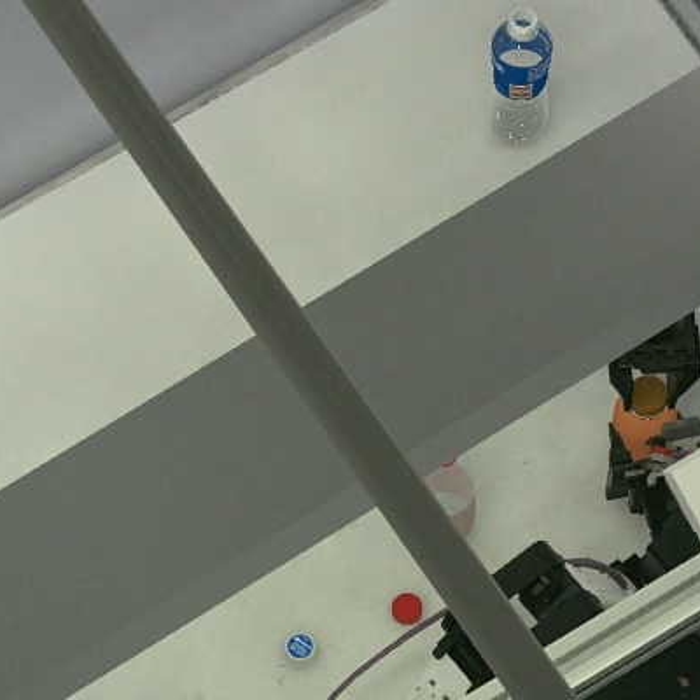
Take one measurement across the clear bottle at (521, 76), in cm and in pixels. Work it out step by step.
Real size ~ 5.5 cm
Edges: (493, 75), (547, 78)
Size in the image = sqrt((547 - 493)**2 + (78 - 75)**2) = 54 px
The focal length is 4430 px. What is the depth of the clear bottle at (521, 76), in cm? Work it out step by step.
Depth = focal length * real size / size in the image = 4430 * 5.5 / 54 = 451.2 cm
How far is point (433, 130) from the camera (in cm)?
467.2
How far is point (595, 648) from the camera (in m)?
3.38
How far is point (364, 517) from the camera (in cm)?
449.4
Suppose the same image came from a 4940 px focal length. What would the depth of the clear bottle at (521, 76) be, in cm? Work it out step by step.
Depth = focal length * real size / size in the image = 4940 * 5.5 / 54 = 503.1 cm
